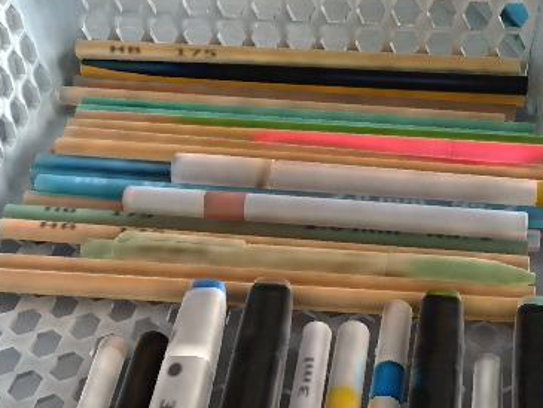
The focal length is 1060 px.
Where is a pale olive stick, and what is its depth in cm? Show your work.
Pixel: (308, 259)
Endpoints: (81, 243), (524, 270)
Span in the image = √((524 - 81)² + (270 - 243)²) = 444 px
Real span ≈ 14.2 cm
Distance from the camera = focal length × real span / span in the image = 1060 × 14.2 / 444 = 33.9 cm
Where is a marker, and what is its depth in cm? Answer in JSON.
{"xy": [319, 174], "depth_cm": 35.5}
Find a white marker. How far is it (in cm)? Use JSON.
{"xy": [183, 393], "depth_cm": 28.0}
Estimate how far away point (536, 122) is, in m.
0.417
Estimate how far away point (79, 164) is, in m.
0.375
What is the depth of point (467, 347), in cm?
31.6
